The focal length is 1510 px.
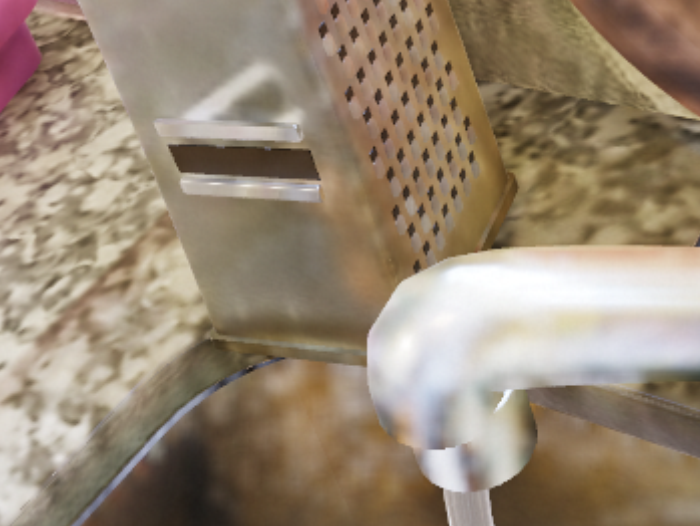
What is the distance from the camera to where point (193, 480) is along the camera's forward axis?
51.1 centimetres

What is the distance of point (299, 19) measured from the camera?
376mm

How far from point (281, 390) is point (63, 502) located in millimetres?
88

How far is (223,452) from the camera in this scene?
0.517 meters

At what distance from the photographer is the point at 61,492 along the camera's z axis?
1.510ft

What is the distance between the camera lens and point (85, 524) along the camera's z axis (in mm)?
480

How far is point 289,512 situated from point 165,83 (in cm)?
19.3

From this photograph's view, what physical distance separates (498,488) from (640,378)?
27.5 cm

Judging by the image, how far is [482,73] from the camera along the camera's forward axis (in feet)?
1.778

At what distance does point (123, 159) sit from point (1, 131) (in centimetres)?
7.0

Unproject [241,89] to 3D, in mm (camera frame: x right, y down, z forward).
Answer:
(-28, -45, 398)

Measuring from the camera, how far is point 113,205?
1.819ft

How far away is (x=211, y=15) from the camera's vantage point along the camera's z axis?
0.384 m

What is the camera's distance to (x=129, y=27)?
15.72 inches

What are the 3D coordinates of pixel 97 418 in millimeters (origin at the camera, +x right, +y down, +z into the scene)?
(-78, 48, 470)

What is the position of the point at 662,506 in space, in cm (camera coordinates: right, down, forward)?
(9.5, 7.4, 45.6)
